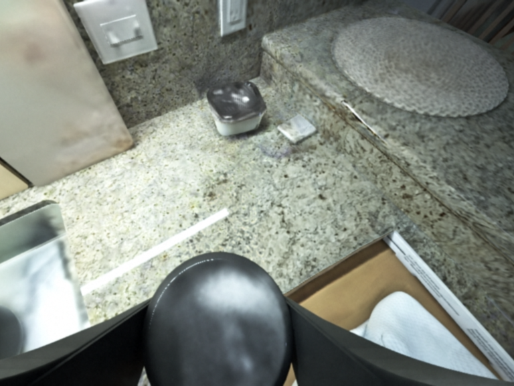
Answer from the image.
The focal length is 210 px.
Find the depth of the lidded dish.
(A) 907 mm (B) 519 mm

(B) 519 mm

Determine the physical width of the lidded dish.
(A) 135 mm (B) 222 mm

(A) 135 mm

